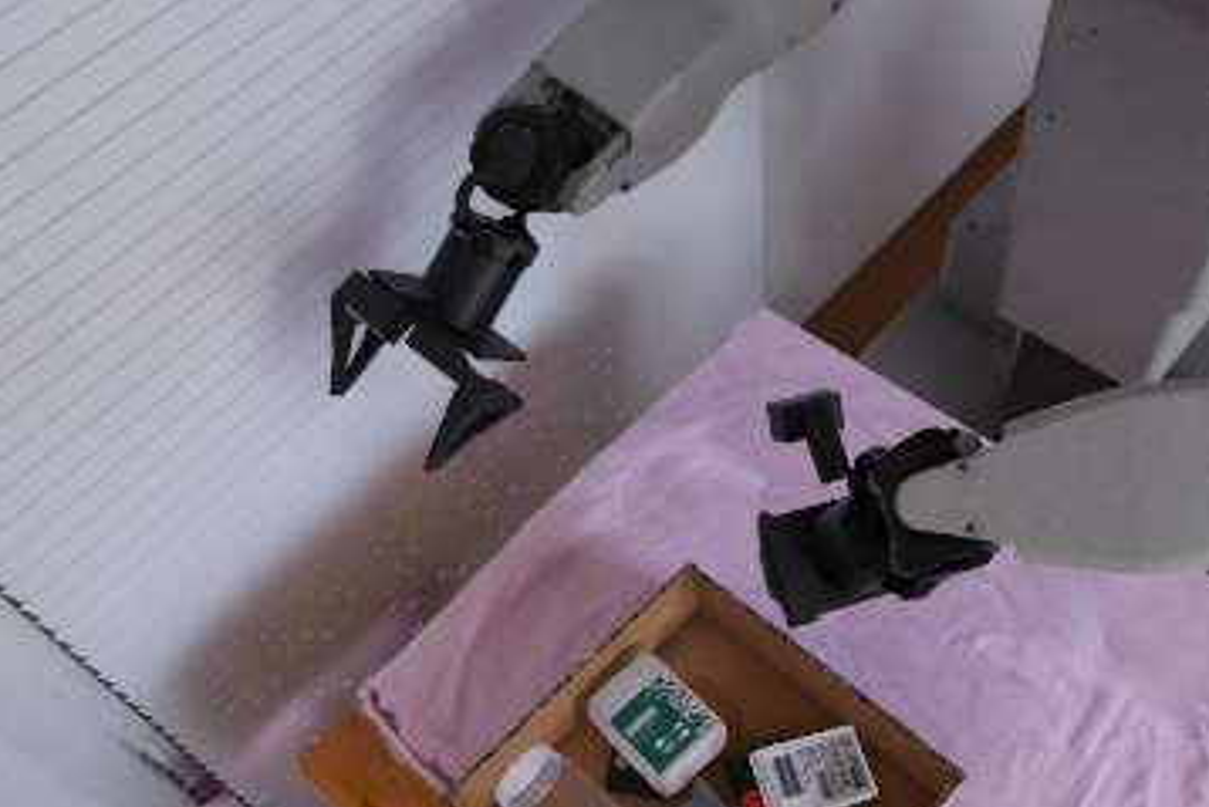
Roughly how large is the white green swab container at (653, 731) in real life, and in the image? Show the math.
Real span ≈ 7.0 cm
Edges: (631, 697), (702, 767)
Span in the image = √((702 − 631)² + (767 − 697)²) = 100 px
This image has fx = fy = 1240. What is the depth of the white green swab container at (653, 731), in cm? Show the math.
Depth = focal length × real span ÷ span in the image = 1240 × 7.0 ÷ 100 = 86.8 cm
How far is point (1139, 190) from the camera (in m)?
0.964
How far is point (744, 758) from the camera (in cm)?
87.1
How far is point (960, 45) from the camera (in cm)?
171.4
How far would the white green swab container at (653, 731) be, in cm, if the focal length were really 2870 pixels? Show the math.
Depth = focal length × real span ÷ span in the image = 2870 × 7.0 ÷ 100 = 200.9 cm
